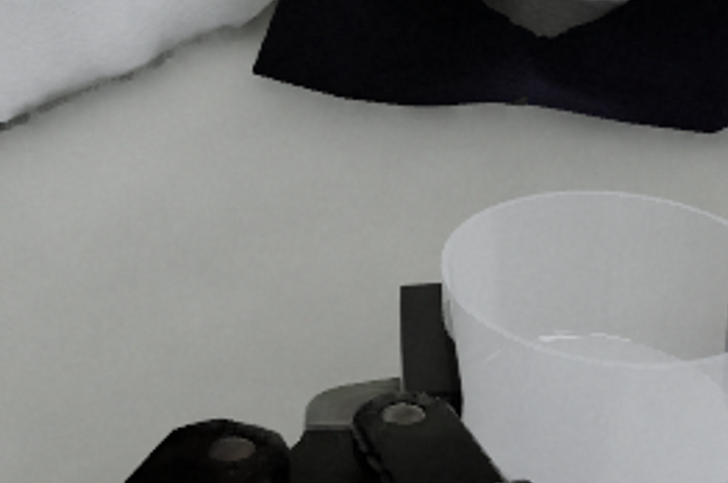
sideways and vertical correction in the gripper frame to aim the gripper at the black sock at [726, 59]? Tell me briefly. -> It's 57 mm right and 17 mm up.
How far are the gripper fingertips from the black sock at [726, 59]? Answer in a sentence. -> The gap between the jaw tips and the black sock at [726, 59] is about 136 mm.
